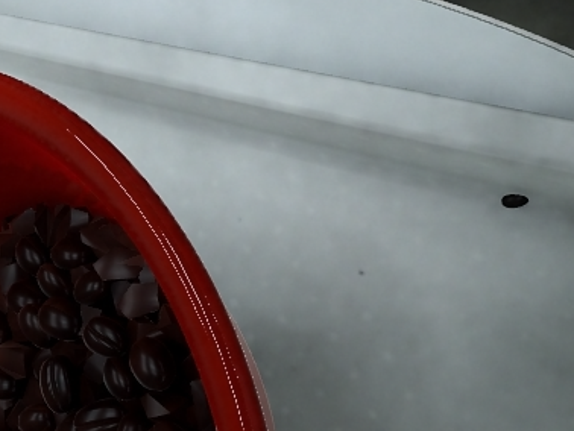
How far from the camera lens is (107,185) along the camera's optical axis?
0.380 ft

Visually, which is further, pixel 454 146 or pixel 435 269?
pixel 435 269

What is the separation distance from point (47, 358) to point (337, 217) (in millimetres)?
91

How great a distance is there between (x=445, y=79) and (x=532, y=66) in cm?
2.3

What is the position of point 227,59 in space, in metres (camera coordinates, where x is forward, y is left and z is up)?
(0.216, 0.016, 0.043)

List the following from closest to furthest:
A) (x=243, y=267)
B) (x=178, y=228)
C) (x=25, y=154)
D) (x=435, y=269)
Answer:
(x=178, y=228) → (x=25, y=154) → (x=435, y=269) → (x=243, y=267)

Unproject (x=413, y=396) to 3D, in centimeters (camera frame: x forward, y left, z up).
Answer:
(21.1, -3.4, -4.9)

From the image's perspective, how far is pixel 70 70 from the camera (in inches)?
9.74

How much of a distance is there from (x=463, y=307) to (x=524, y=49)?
0.231 ft

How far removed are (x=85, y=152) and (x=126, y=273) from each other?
45mm

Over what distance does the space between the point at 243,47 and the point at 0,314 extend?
4.45 inches

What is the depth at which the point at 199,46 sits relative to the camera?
25.3 cm

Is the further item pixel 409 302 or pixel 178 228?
pixel 409 302

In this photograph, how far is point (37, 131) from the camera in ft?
0.405

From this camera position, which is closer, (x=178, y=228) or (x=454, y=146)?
(x=178, y=228)

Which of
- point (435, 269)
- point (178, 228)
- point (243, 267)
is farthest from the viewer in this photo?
point (243, 267)

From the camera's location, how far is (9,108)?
4.95 inches

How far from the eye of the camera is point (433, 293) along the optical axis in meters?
0.210

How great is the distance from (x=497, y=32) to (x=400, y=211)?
5.5 cm

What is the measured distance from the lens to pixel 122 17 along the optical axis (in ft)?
0.876

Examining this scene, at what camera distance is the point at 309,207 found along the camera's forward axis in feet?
0.744

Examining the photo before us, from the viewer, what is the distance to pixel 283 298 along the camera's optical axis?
0.229m

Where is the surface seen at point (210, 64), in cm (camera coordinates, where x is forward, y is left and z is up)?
(21.9, 2.1, 4.2)
